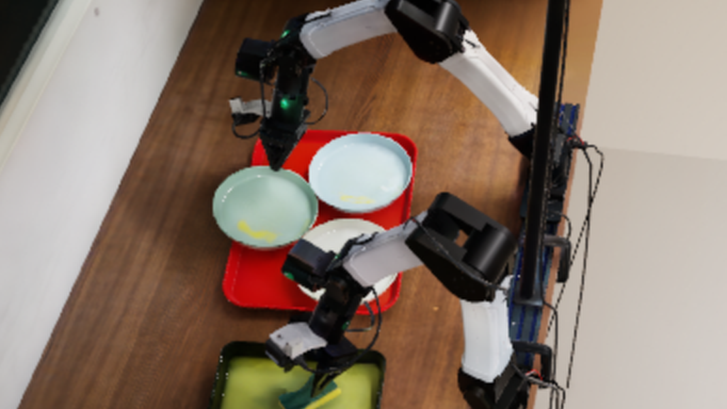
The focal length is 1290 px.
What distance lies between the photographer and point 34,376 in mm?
2100

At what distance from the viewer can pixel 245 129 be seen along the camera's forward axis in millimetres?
2433

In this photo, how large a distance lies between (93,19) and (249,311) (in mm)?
558

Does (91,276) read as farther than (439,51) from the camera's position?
Yes

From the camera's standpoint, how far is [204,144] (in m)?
2.415

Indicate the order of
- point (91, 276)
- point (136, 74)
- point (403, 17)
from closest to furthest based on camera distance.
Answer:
point (403, 17) < point (91, 276) < point (136, 74)

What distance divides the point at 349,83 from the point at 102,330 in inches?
27.36

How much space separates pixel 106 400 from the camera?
2059mm

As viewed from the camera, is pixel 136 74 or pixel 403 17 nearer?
pixel 403 17

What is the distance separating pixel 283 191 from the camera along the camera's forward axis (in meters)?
2.307

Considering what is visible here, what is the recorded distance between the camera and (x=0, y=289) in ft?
6.418

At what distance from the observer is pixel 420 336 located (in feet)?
6.884

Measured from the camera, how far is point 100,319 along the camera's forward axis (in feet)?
7.106

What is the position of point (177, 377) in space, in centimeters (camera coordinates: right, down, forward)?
(-30.1, 28.2, 207.8)

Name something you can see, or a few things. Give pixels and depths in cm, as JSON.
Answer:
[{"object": "light blue plate", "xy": [383, 163], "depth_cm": 234.2}, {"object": "pale green plate", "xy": [242, 210], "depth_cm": 227.3}]

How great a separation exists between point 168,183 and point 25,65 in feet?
1.379

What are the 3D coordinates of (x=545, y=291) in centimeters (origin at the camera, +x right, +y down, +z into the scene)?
(29.5, 14.1, 210.8)

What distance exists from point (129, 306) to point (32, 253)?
0.208 m
